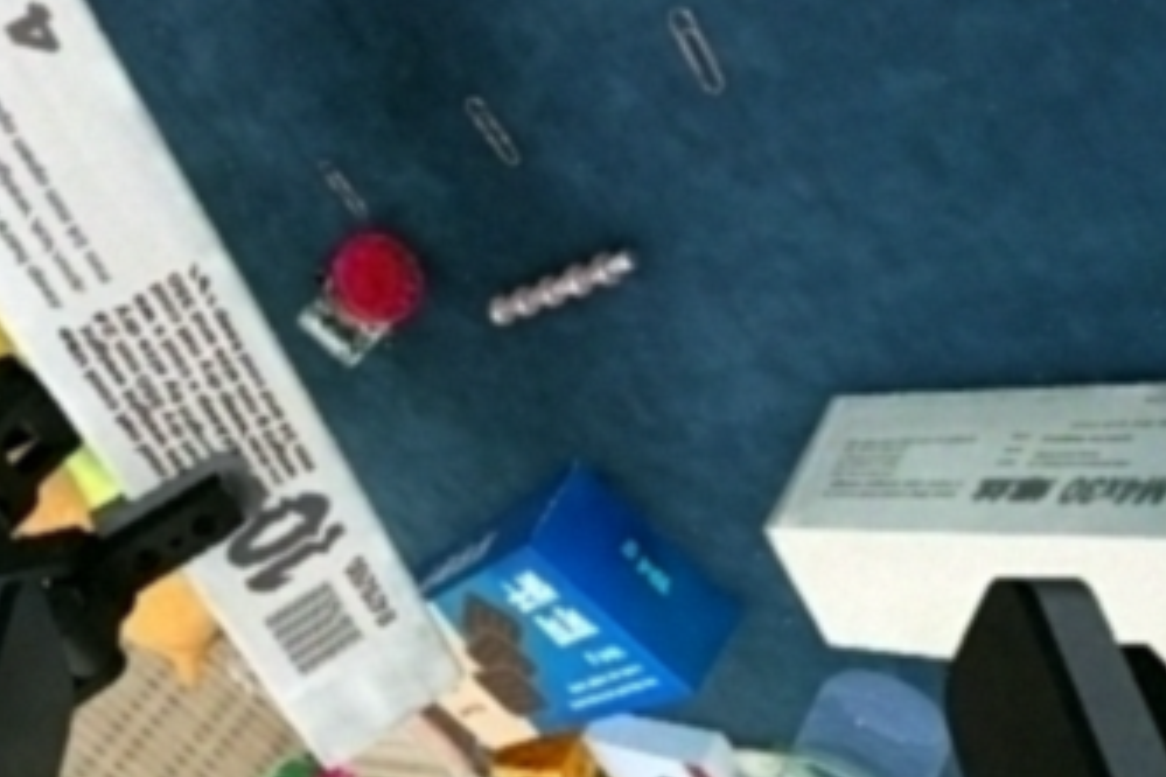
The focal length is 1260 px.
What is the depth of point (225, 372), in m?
0.294
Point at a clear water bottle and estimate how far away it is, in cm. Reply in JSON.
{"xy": [880, 757], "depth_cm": 50.6}
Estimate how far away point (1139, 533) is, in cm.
32.1
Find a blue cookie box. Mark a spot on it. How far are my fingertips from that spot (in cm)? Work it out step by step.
Where the fingertips would meet: pixel (509, 580), depth ≈ 12.2 cm
Blue cookie box: pixel (593, 617), depth ≈ 53.7 cm
Forward = object depth − fingertip depth = 53.7 − 12.2 = 41.5 cm
Right of the fingertips ≈ 5.6 cm
Down from the fingertips ≈ 8.2 cm
Distance = √(forward² + right² + down²) = √(41.5² + 5.6² + 8.2²) = 42.7 cm
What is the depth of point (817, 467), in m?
0.411
